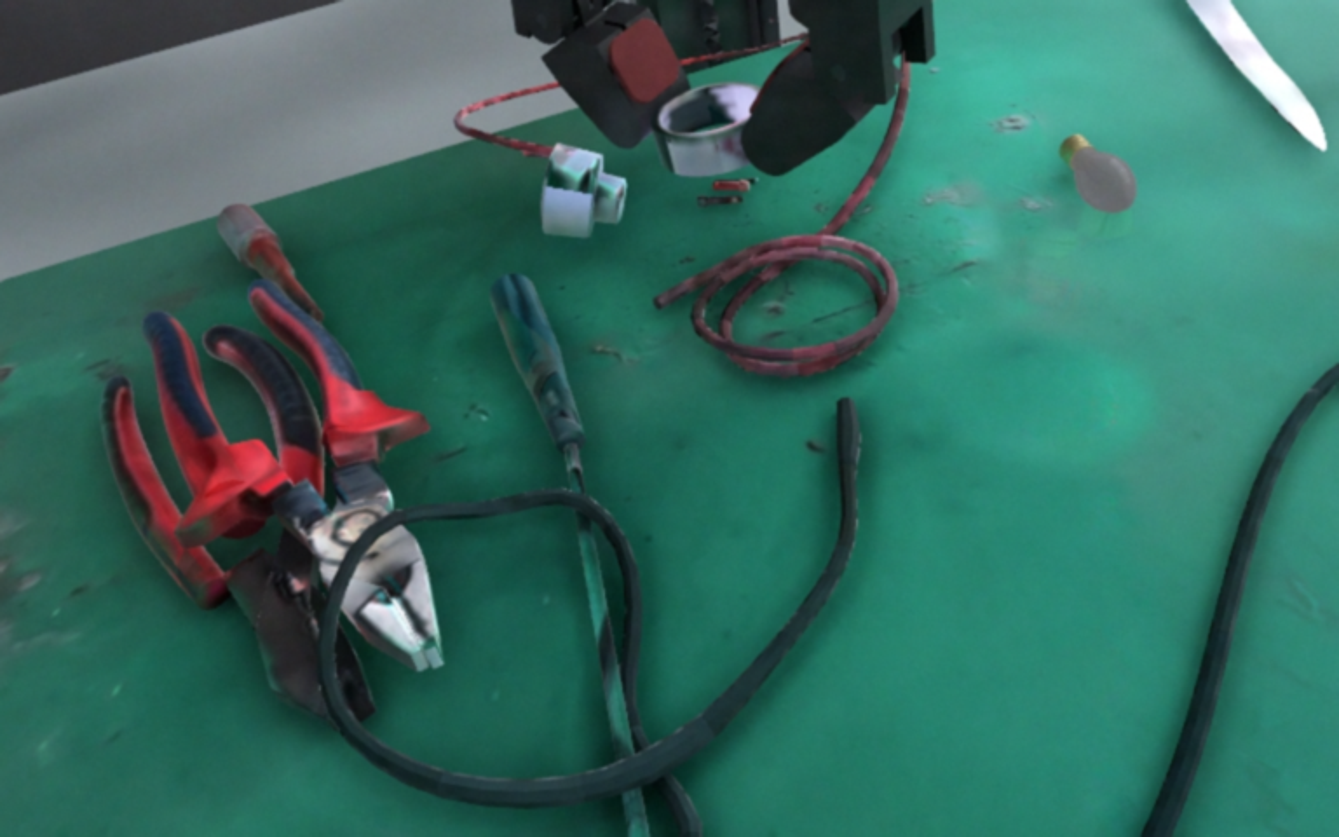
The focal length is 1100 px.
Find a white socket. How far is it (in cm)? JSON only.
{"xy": [583, 206], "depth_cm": 45.9}
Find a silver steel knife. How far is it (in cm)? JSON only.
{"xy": [1226, 25], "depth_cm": 52.5}
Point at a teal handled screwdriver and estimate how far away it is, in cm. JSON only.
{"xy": [516, 299], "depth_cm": 42.6}
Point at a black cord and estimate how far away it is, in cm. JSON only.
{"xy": [525, 790], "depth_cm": 27.8}
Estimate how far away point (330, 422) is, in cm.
38.8
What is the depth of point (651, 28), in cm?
47.6
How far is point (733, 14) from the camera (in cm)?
111.3
